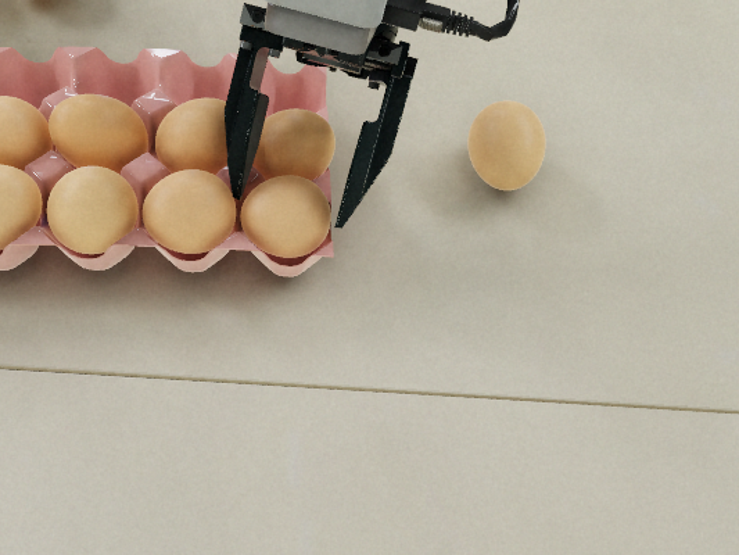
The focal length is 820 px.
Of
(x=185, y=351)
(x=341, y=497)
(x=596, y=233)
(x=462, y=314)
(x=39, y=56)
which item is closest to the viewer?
(x=341, y=497)

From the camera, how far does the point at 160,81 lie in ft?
1.52

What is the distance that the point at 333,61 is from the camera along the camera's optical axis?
1.337 ft

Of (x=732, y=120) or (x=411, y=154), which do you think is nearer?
(x=411, y=154)

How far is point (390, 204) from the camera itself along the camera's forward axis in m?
0.47

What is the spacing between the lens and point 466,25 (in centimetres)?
32.4

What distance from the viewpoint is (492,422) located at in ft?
1.30

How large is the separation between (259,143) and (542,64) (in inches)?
9.00

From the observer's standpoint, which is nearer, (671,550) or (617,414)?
(671,550)

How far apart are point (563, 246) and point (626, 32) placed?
0.681 ft

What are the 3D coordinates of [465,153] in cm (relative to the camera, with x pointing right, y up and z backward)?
(5.8, 7.5, -49.9)

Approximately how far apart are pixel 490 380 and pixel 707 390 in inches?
4.33

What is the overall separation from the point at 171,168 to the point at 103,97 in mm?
49

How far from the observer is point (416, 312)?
42.8 centimetres

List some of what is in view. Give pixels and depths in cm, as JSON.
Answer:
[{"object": "egg", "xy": [305, 212], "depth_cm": 39.4}]

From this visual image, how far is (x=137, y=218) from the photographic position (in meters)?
0.41

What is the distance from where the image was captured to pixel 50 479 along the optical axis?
0.36 m

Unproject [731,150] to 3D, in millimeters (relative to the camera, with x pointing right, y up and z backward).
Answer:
(226, 79, -521)
